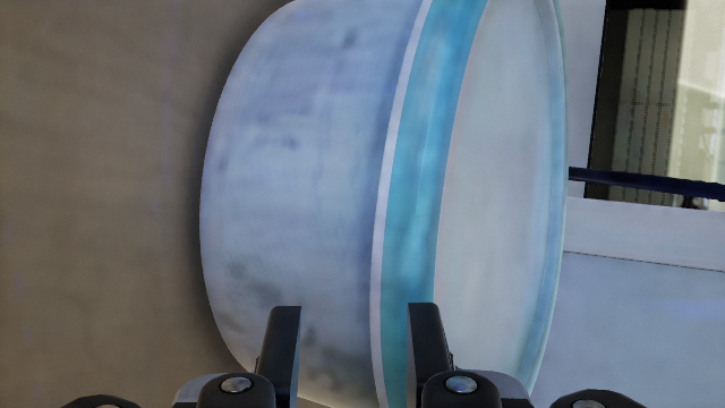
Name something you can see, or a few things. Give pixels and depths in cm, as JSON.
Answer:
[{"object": "dark navy strip", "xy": [690, 185], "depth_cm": 58.0}]

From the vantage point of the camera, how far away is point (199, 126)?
0.778 feet

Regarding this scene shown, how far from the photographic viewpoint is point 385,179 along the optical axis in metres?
0.195

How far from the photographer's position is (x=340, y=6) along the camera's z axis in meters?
0.241

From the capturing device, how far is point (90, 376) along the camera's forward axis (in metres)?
0.206

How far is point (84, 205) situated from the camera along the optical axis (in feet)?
0.650

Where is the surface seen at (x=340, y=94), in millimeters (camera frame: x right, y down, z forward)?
(-6, -29, 217)

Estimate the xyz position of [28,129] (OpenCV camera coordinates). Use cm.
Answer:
(-7.3, -1.6, 18.0)

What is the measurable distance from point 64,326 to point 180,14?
8.9cm

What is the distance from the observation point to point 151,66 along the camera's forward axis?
0.215 m

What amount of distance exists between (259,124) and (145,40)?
0.122ft

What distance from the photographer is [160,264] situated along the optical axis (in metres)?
0.227

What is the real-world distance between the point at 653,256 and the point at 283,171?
0.425 m

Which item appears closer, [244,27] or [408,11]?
[408,11]

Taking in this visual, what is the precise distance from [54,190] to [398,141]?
8.1 cm

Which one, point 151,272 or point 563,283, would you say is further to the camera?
point 563,283

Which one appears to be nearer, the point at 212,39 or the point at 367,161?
the point at 367,161

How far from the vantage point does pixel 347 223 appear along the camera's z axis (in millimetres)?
209
